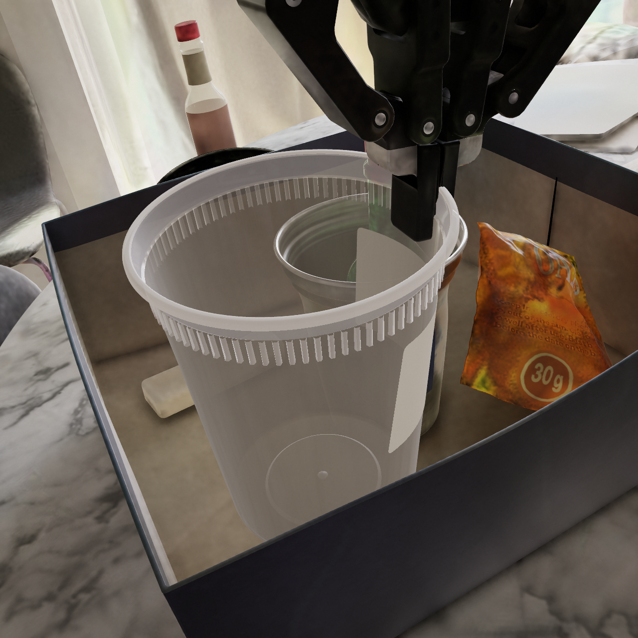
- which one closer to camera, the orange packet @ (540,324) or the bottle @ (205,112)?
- I'd say the orange packet.
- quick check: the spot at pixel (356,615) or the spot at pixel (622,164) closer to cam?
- The spot at pixel (356,615) is nearer.
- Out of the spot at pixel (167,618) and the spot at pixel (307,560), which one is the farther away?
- My answer is the spot at pixel (167,618).
